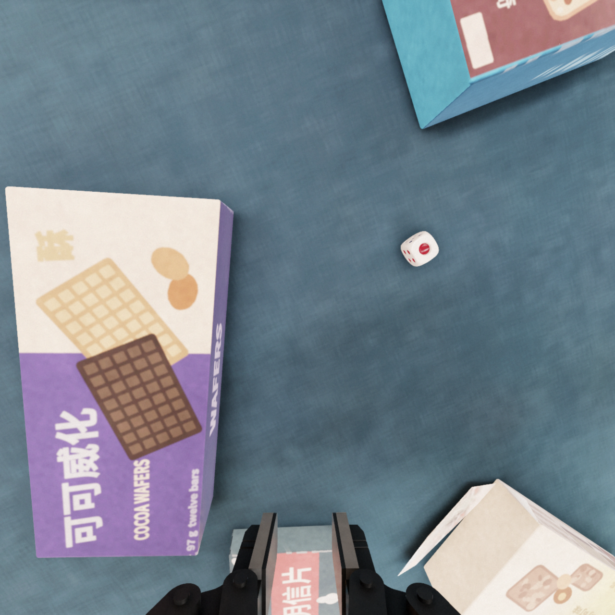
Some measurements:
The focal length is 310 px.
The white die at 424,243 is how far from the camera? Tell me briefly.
It's 202 millimetres away.
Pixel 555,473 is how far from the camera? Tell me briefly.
It's 265 millimetres away.
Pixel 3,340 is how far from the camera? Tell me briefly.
It's 206 millimetres away.
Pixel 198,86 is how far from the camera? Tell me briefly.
It's 189 millimetres away.
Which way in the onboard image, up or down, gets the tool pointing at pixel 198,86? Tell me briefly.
Camera frame says up.
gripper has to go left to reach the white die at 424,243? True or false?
False.
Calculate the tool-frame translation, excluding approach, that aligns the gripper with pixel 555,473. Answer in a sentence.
It's 213 millimetres to the right and 26 millimetres down in the gripper's frame.
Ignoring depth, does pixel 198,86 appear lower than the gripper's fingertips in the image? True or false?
False.
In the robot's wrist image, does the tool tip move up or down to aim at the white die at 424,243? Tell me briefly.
Up, as the camera sees it.
